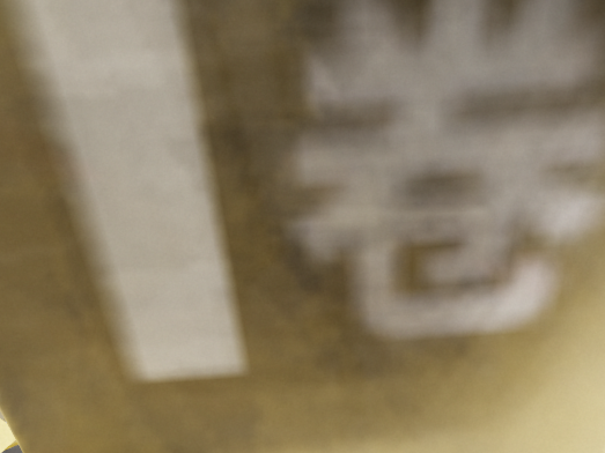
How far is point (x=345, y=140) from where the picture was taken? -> I'd say 1.9 cm.
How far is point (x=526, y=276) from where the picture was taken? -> I'd say 2.2 cm.
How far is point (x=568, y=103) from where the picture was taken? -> I'd say 1.9 cm.
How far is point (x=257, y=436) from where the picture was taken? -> I'd say 2.7 cm.
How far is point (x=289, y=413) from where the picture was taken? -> I'd say 2.6 cm.
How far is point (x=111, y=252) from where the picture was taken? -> I'd say 2.2 cm.
